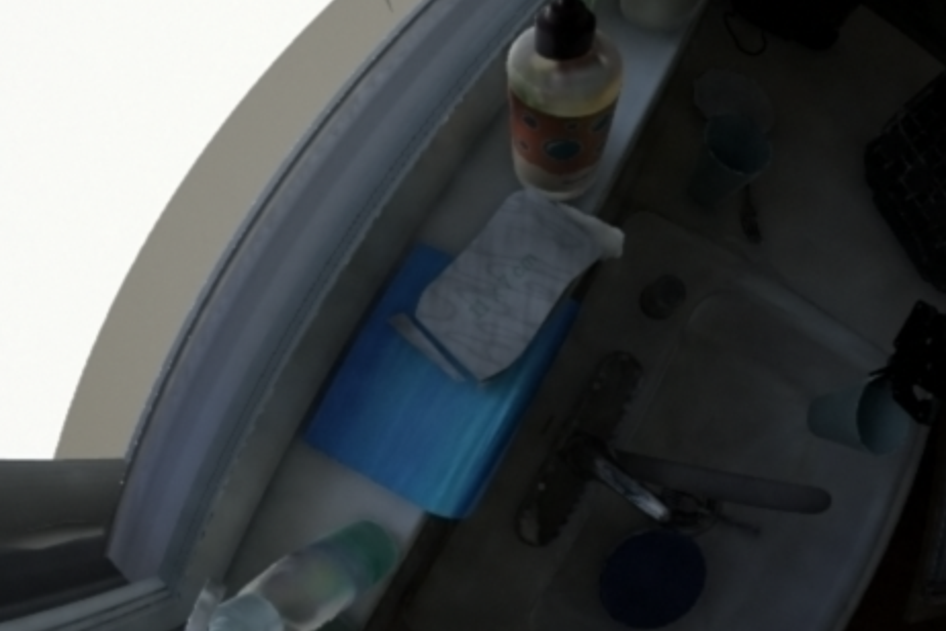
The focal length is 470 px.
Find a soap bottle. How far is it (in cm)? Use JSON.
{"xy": [580, 101], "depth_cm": 20.9}
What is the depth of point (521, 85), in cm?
21.3
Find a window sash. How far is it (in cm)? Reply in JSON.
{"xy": [230, 464], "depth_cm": 22.9}
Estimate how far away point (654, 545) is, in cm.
66.4
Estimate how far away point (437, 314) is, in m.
0.278
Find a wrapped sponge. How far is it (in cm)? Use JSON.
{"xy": [490, 339], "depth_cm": 27.6}
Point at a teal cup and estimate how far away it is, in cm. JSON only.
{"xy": [830, 412], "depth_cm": 43.5}
